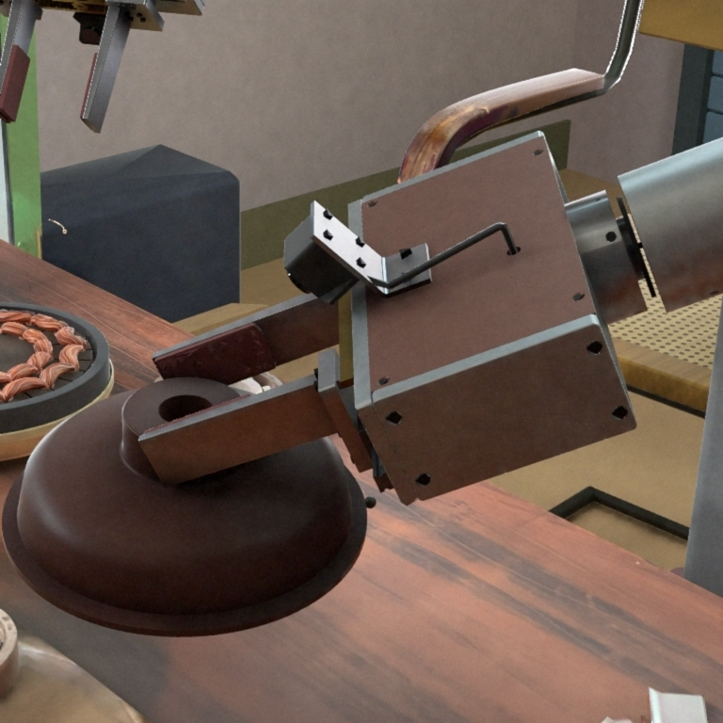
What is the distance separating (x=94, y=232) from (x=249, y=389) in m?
1.528

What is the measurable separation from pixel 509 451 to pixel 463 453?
0.015 metres

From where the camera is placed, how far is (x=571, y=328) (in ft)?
1.675

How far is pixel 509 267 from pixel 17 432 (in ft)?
1.335

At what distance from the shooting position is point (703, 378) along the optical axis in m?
1.725

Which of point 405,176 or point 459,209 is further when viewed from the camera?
point 405,176

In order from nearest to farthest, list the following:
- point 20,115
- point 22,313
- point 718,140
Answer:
1. point 718,140
2. point 22,313
3. point 20,115

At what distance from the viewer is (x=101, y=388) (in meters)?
0.927

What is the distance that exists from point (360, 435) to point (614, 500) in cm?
192.3

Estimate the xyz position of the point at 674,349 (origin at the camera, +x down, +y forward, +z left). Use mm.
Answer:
(-13, 1791, -346)

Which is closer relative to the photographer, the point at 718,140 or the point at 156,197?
the point at 718,140

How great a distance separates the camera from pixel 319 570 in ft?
1.983

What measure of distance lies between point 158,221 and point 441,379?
2.046 metres

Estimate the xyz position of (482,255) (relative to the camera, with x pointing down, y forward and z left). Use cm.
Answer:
(-3.7, 57.2, -4.3)

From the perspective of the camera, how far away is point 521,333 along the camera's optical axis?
52.0cm

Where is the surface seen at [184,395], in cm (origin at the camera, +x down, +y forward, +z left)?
(1.3, 62.1, 6.8)

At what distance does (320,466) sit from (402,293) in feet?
0.286

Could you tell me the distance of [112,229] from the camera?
2463 mm

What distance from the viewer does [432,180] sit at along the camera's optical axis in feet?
2.092

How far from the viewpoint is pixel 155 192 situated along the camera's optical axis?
2.523m

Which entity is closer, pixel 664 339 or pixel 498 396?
pixel 498 396

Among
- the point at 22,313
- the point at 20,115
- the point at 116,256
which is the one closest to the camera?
the point at 22,313

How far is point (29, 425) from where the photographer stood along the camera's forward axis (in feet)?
2.901
